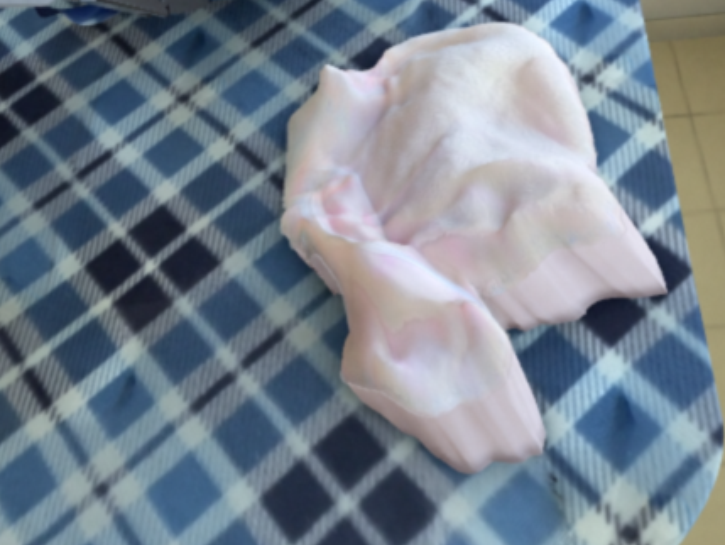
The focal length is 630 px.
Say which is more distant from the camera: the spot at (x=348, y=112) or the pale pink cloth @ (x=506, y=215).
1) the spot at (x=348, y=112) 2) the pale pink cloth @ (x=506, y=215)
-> 1)
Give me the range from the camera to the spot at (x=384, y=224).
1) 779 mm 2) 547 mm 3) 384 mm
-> 2)
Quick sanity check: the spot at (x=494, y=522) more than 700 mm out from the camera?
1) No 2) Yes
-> 1)
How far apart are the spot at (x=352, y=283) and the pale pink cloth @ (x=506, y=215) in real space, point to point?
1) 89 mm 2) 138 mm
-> 2)
